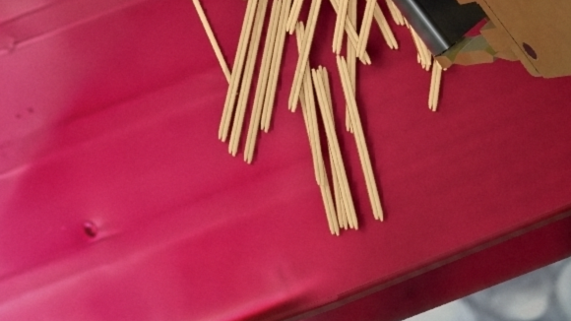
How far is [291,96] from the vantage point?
2.716 feet

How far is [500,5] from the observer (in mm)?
643

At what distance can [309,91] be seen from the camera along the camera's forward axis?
0.830 metres

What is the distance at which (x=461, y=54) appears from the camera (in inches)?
27.84

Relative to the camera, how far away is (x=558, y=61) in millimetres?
637

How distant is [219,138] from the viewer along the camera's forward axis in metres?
0.826

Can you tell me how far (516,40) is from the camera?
0.650 m
